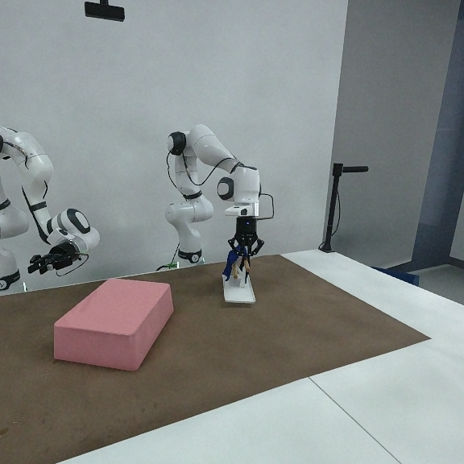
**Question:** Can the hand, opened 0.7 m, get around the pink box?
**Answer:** yes

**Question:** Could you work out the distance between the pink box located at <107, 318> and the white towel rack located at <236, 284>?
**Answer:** 0.546 m

